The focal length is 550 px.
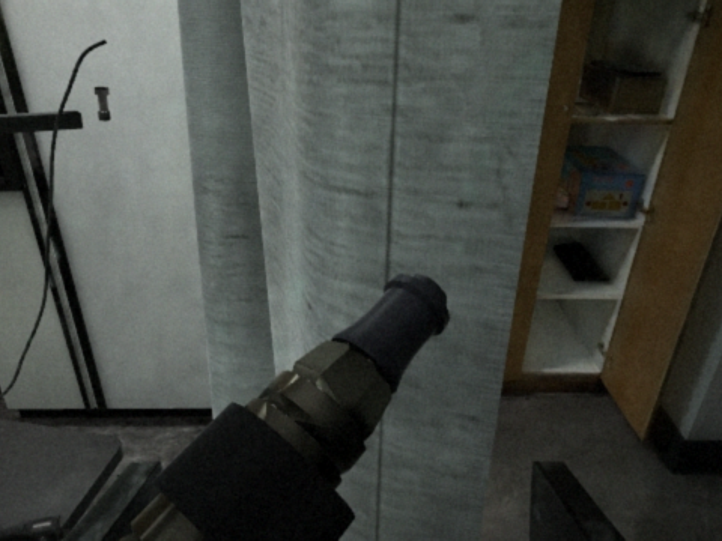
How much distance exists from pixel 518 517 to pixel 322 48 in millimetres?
1866

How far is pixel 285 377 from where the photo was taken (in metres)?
0.066

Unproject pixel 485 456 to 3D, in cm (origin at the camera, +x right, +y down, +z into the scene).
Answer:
(4.0, 5.9, 17.7)

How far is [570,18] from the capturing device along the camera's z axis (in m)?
1.536

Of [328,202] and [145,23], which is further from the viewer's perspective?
[145,23]

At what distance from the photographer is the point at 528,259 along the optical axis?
1.893m

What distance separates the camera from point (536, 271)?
1916mm

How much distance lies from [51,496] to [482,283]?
2.278ft

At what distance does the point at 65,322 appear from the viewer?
181.3cm

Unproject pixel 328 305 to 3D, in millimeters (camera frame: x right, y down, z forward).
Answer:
(-10, 11, 175)

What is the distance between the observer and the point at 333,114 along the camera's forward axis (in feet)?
0.484

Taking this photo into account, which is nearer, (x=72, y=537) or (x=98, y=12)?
(x=72, y=537)

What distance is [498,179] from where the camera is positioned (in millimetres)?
138

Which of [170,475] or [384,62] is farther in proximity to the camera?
[384,62]

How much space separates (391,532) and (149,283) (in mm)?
1701

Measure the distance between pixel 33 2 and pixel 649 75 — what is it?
5.690 ft

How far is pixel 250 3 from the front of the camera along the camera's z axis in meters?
0.226
